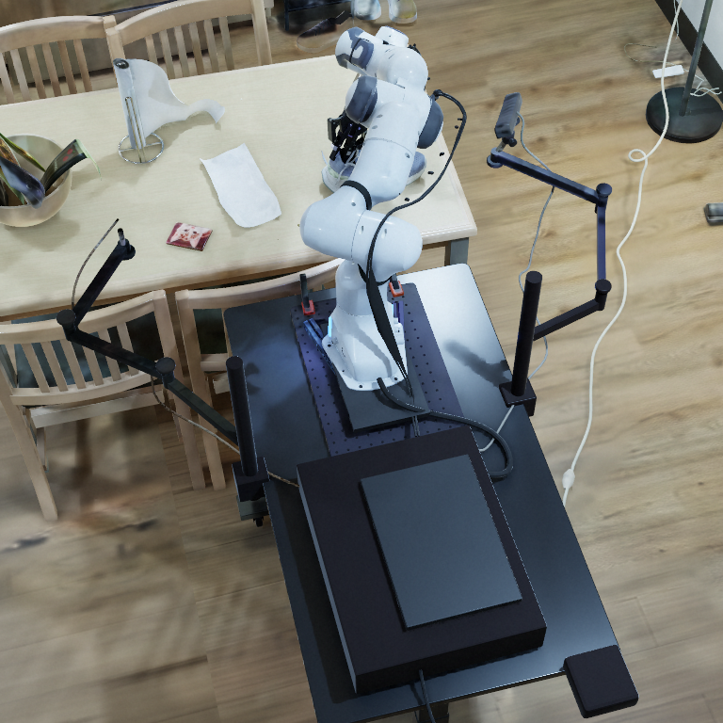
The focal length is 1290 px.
How far is point 194,300 located from point 67,550? [m] Number only.
0.98
What is the direct line distance between the white sheet @ 246,208 and the wooden chair @ 183,10? [m] Number only.
0.74
Compute the depth of the wooden chair @ 183,10 in camera coordinates. [m] Number only.
3.70
Could you estimate how far the white sheet @ 246,208 is from the camera? [m] Number only.
3.34
Give me the depth of point 228,14. [m] Number only.
3.74
Check whether the distance from the camera to point 153,472 is below 2 m. Reply YES or NO.
NO.
